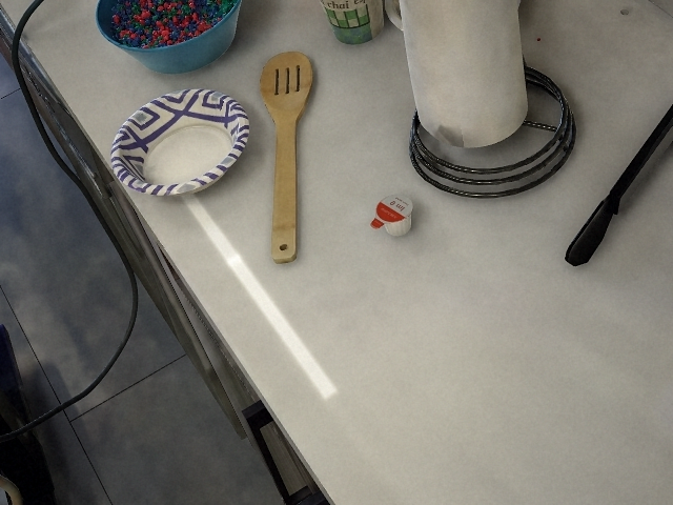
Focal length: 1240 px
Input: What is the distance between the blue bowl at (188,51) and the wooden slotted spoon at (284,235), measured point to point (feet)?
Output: 0.9
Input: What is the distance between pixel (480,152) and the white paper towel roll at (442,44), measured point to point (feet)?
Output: 0.6
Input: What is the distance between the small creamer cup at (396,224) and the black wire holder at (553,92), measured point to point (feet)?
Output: 0.7
